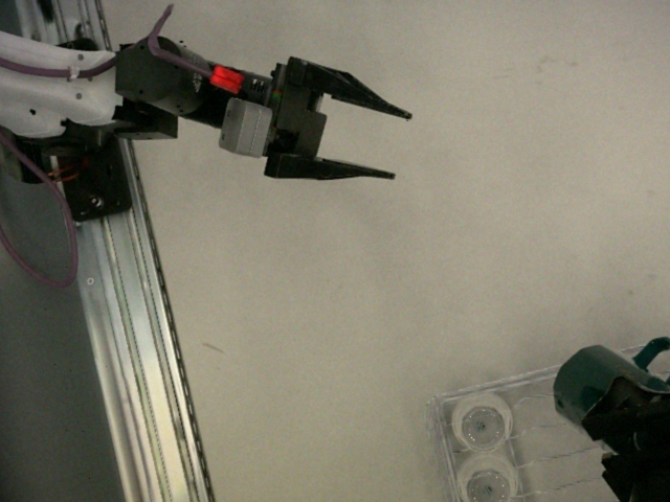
**Question:** What's the depth of point <47, 319> in this frame? Measure in inches.
**Answer:** Somewhere near 47.7 inches.

**Question:** Measure the white wire dish rack at <519, 385> to the clear cup at <483, 416>, straight line. Measure in inches.
**Answer:** About 2.5 inches, straight-line.

**Question:** What's the distance to the clear cup at <483, 416> from the camera position? Measure in inches.
**Answer:** Around 42.6 inches.

**Question:** I'd like to know the distance between point <155, 439> and point <554, 244>. Measure in inches.
**Answer:** Roughly 19.2 inches in a straight line.

